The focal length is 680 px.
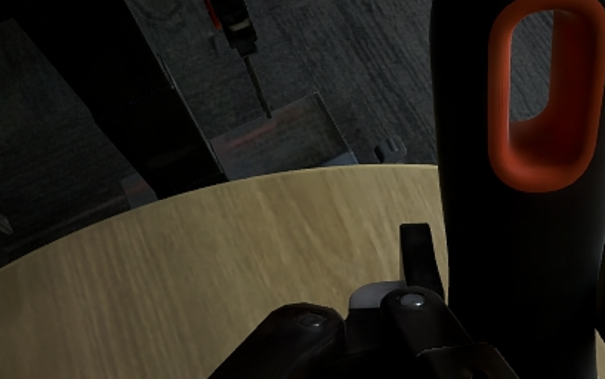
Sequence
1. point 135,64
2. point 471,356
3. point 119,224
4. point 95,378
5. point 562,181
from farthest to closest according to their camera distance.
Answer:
point 135,64, point 119,224, point 95,378, point 562,181, point 471,356

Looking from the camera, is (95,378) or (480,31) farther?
(95,378)

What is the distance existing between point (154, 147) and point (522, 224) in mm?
632

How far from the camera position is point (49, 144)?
1290 millimetres

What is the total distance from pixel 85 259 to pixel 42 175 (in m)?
0.899

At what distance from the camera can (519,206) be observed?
127mm

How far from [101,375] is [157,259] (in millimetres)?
73

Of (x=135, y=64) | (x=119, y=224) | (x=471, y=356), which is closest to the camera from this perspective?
(x=471, y=356)

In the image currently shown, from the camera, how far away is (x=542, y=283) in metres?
0.134

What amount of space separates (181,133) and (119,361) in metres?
0.352

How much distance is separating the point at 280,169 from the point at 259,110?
26.6cm

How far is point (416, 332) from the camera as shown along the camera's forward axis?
0.366 ft

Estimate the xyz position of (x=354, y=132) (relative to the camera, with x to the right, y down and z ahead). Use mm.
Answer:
(95, -105, 1248)

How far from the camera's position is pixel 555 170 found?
4.89 inches

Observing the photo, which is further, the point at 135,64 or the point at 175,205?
the point at 135,64

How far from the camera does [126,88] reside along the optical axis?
0.620m

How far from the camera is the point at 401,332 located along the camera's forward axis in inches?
4.43

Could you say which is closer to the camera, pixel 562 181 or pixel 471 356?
pixel 471 356

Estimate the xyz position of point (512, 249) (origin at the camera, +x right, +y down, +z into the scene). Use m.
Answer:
(0.041, 0.012, 0.131)

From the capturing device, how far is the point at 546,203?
0.413ft

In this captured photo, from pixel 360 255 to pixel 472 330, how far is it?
0.913ft

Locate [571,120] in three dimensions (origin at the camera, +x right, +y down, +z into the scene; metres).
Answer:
(0.050, -0.013, 0.122)

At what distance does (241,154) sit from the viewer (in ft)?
3.477
